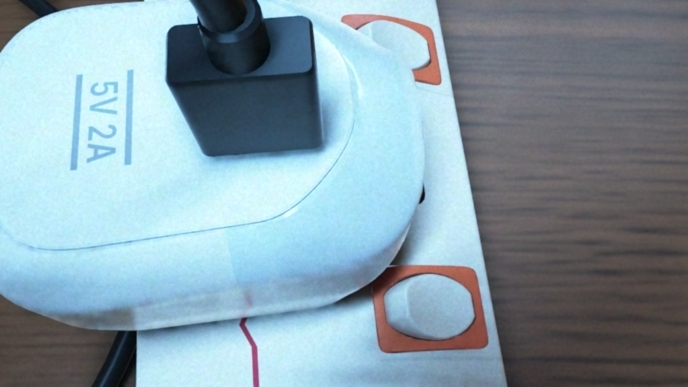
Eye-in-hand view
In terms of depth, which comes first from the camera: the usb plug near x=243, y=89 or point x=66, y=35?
The usb plug near x=243, y=89
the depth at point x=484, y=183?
Approximately 14.8 centimetres
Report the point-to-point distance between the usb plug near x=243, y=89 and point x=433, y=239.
Approximately 5.9 centimetres
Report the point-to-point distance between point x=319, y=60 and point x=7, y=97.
Approximately 4.3 centimetres
